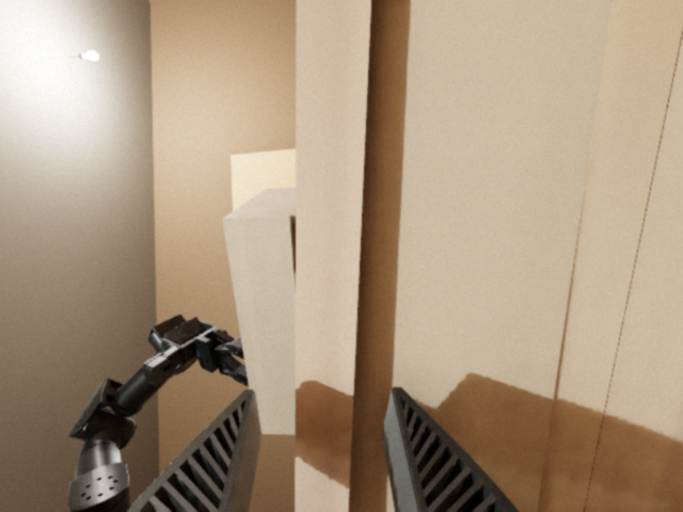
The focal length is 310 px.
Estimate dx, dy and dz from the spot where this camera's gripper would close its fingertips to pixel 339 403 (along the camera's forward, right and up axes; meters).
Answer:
(0.006, 0.006, -0.002)

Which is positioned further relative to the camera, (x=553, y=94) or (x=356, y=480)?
(x=356, y=480)

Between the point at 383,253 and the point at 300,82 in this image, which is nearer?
the point at 300,82

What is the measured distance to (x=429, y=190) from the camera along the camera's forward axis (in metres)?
0.106

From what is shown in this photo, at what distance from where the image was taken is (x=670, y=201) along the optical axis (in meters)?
0.108

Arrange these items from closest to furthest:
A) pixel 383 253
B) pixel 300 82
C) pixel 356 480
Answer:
1. pixel 300 82
2. pixel 383 253
3. pixel 356 480

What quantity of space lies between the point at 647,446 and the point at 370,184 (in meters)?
0.149

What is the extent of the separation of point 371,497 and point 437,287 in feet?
0.316

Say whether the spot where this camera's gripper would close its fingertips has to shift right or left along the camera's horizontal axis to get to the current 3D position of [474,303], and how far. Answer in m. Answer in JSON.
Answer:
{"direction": "right", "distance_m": 0.054}

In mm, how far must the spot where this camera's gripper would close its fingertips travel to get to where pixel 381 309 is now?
39

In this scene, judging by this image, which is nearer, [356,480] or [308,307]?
[308,307]

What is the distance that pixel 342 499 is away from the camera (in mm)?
120

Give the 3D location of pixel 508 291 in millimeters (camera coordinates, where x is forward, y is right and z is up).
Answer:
(114, 58, -13)

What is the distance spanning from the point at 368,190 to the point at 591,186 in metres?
0.072

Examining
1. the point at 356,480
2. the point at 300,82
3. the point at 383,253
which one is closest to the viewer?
the point at 300,82

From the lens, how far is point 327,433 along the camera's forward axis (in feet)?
0.373

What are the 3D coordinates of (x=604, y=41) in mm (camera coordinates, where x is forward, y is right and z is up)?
(97, 77, 63)

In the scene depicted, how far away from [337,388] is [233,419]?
0.122 feet

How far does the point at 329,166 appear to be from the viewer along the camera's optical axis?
0.095 metres

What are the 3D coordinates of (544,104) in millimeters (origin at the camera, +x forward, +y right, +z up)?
(101, 62, 47)

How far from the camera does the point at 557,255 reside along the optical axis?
0.364 ft

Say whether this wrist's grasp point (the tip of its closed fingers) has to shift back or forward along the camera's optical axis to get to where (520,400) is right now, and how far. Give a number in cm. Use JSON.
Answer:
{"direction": "forward", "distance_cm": 1.8}

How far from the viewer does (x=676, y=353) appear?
0.395ft

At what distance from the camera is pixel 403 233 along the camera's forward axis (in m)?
0.109

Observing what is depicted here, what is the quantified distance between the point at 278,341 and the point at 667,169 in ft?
1.331

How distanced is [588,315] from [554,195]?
4.6 centimetres

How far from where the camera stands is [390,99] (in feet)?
0.329
